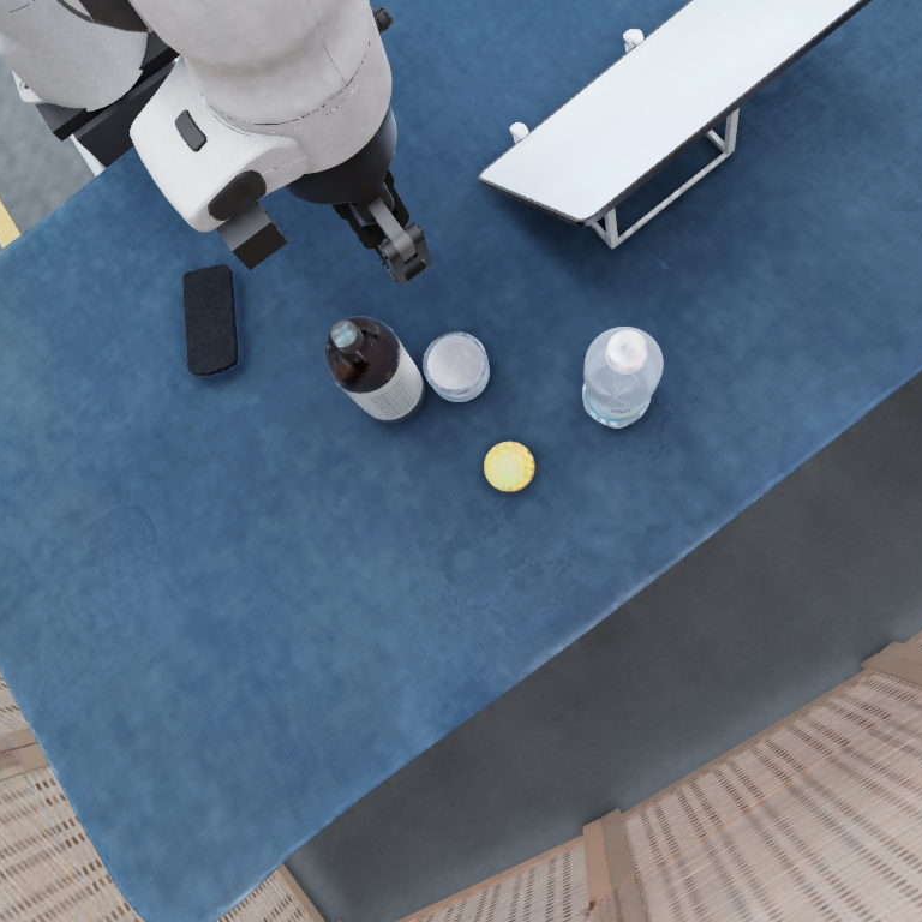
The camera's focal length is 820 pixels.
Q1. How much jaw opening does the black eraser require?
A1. 0.06m

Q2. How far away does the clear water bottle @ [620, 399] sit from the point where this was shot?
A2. 0.65m

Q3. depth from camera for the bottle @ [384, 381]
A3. 0.68m

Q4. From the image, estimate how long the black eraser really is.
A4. 0.12m

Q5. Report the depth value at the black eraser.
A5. 0.84m

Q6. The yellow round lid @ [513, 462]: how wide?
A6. 0.05m

